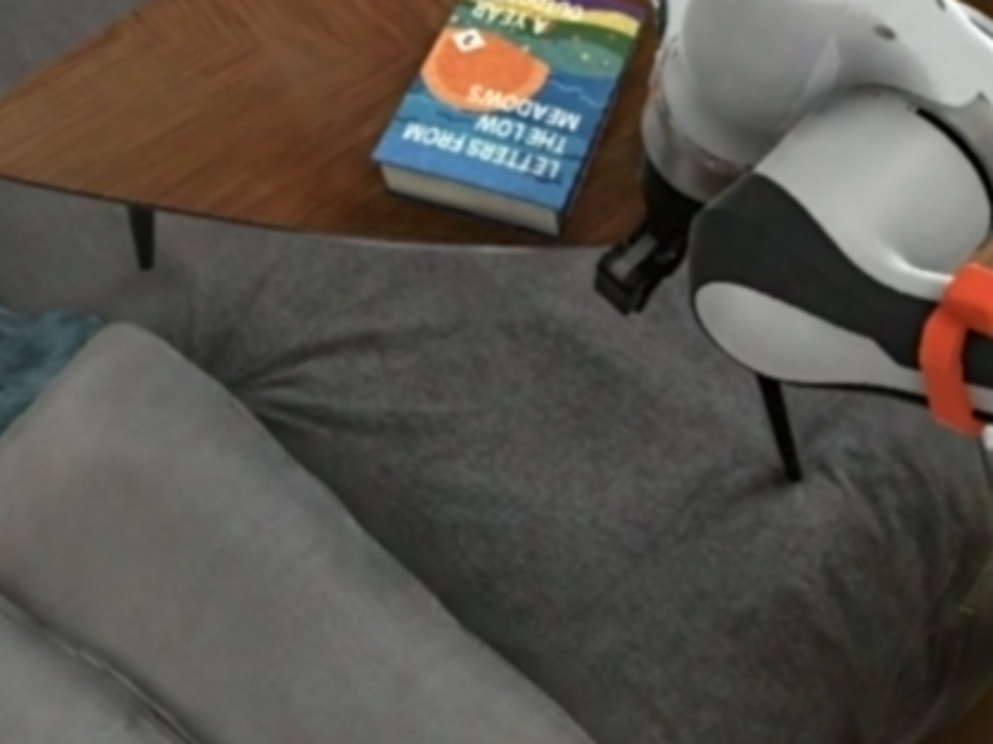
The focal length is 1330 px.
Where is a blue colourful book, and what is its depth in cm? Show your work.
Pixel: (526, 127)
Edges: (423, 65), (600, 135)
Span in the image = sqrt((600 - 423)**2 + (135 - 65)**2) = 190 px
True span ~ 16.8 cm
Depth = focal length * true span / span in the image = 1330 * 16.8 / 190 = 117.6 cm
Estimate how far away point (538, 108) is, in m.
1.100
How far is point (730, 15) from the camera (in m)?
0.562
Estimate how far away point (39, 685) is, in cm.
118.4
